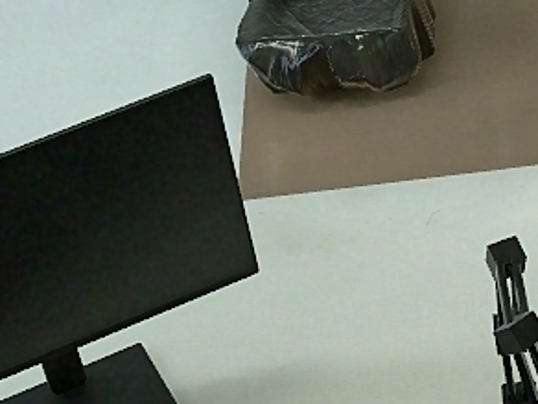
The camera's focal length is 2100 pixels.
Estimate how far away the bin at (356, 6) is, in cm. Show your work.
True size ≈ 30.5 cm
Edge pixels: (245, 13), (432, 4)
Apparent size = √((432 − 245)² + (13 − 4)²) = 187 px
Depth = focal length × true size / apparent size = 2100 × 30.5 / 187 = 342.5 cm
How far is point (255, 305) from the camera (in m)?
2.95
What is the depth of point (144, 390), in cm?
282.5
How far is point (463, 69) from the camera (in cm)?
332.3
